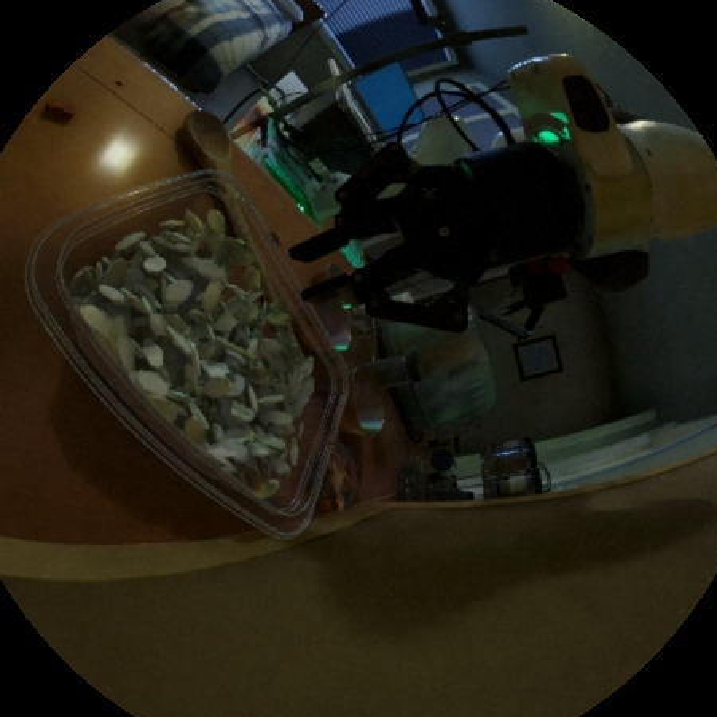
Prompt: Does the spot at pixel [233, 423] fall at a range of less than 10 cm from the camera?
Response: no

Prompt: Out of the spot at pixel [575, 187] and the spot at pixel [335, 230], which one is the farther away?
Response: spot at pixel [335, 230]

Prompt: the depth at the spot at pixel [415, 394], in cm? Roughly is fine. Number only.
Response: 53

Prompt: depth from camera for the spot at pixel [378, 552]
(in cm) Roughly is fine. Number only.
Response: 15

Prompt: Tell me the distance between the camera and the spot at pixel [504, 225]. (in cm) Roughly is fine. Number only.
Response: 12

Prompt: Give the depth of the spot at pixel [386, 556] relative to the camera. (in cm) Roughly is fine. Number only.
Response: 14

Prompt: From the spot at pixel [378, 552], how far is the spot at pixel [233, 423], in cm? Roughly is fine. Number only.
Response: 12

